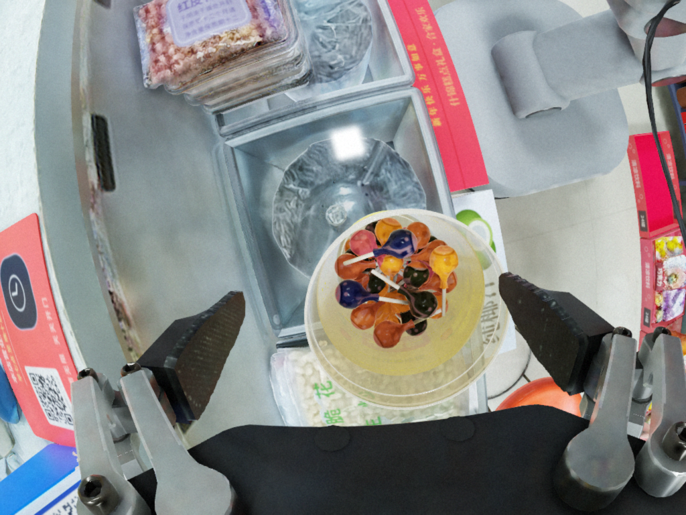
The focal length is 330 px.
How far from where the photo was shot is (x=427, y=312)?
0.887 feet

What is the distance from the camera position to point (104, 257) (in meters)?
0.186

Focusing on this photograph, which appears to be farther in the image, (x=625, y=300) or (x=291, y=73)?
(x=625, y=300)

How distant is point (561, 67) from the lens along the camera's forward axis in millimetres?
510

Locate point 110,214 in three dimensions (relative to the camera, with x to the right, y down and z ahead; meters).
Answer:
(-0.174, -0.032, 0.199)

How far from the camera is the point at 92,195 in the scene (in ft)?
0.597

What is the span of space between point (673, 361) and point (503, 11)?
3.176 feet

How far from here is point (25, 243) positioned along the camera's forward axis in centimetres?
12.6

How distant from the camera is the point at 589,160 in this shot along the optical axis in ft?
2.198

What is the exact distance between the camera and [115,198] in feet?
0.680

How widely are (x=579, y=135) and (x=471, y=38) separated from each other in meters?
0.375

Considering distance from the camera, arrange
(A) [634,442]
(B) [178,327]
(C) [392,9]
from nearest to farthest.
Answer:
(A) [634,442], (B) [178,327], (C) [392,9]

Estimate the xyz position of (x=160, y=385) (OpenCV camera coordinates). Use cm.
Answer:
(-4.8, 3.4, 7.1)

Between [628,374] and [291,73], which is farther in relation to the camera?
[291,73]

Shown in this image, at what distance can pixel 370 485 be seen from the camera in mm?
37

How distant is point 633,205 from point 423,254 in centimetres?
125.9

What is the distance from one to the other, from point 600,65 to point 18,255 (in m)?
0.890

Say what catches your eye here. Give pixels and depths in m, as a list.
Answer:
- stacked food containers (214, 76): 0.277 m
- blue lollipop (348, 291): 0.273 m
- stacked food container (267, 77): 0.318 m
- dark lollipop (421, 301): 0.272 m
- orange-red lollipop (390, 337): 0.275 m
